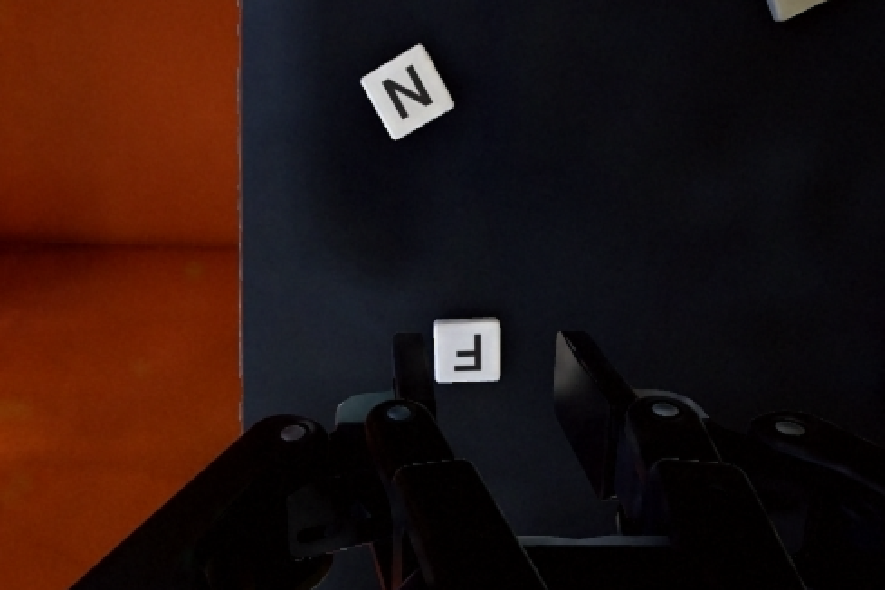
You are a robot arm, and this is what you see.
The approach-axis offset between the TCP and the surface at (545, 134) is 3.6 cm.
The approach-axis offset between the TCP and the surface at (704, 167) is 3.5 cm.
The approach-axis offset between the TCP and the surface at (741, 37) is 3.5 cm.
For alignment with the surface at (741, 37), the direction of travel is right.
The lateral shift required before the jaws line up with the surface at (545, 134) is 1.9 cm to the right.
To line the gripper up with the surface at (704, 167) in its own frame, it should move 6.2 cm to the right and 4.3 cm up.
